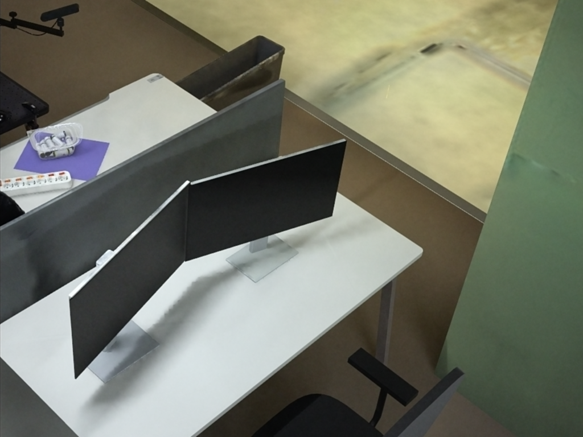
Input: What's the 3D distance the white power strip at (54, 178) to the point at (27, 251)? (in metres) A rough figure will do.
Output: ~0.7 meters.
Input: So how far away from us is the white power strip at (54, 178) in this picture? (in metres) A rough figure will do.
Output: ~3.7 meters.
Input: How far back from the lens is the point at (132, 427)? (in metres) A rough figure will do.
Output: ~3.0 meters.
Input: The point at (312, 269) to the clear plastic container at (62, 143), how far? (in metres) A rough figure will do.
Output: ~1.1 meters.
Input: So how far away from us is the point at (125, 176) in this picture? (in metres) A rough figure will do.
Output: ~3.3 meters.
